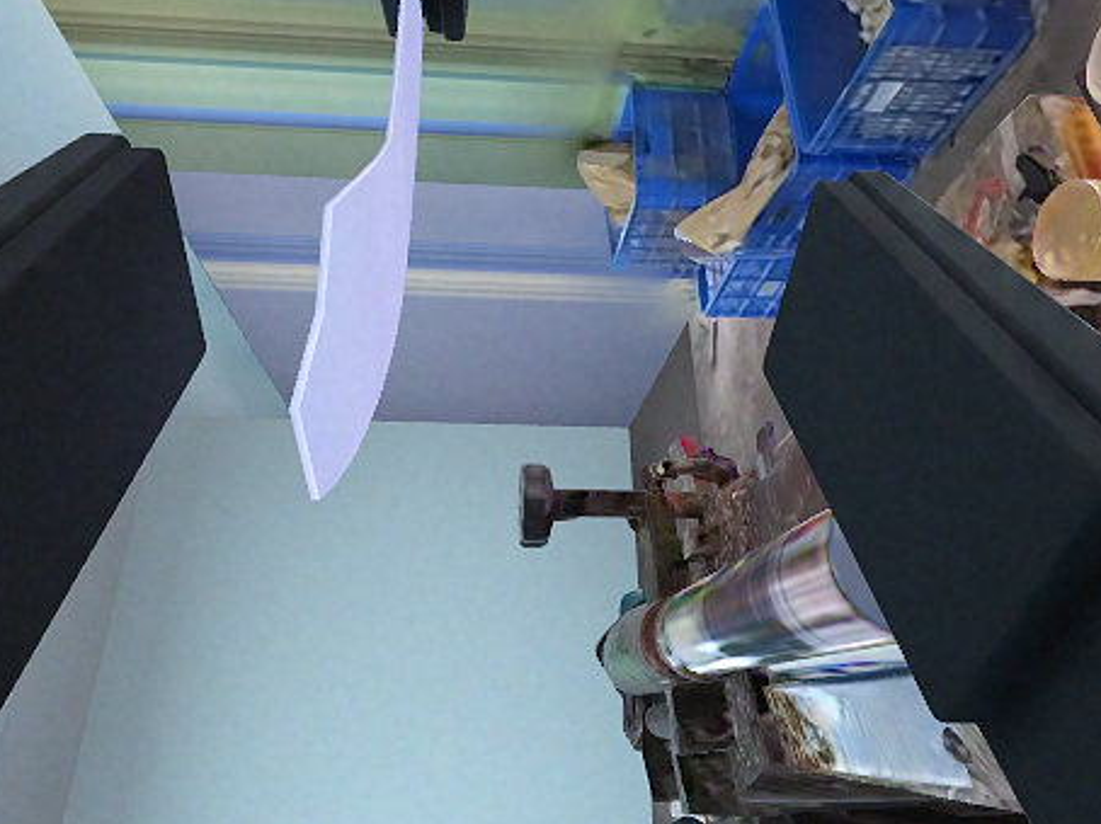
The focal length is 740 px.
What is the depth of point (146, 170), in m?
0.064
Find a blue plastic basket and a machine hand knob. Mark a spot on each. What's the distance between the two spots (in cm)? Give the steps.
Blue plastic basket: pixel (917, 78), depth ≈ 152.8 cm
Machine hand knob: pixel (542, 495), depth ≈ 37.2 cm
Difference in the image plane ≈ 101.4 cm
Depth difference = 152.8 - 37.2 = 115.6 cm
Total distance = sqrt(difference in the image plane^2 + depth difference^2) = sqrt(101.4^2 + 115.6^2) = 153.8 cm
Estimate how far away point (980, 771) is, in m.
0.192
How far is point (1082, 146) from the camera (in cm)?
90.0
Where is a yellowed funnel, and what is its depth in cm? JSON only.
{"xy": [1090, 243], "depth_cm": 72.5}
